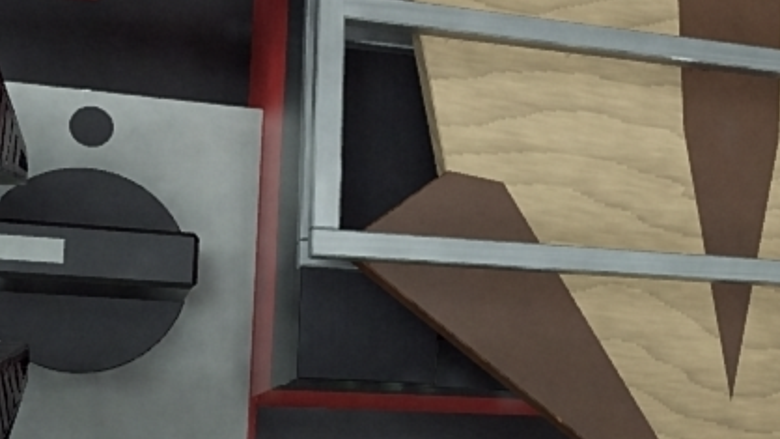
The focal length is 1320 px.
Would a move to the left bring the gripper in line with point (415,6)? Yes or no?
no
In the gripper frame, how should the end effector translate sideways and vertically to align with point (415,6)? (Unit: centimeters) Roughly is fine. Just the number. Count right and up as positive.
6, 4
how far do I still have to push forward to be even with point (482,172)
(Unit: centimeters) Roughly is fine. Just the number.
1
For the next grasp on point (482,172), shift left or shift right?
right
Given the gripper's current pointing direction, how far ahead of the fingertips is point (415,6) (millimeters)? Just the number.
7
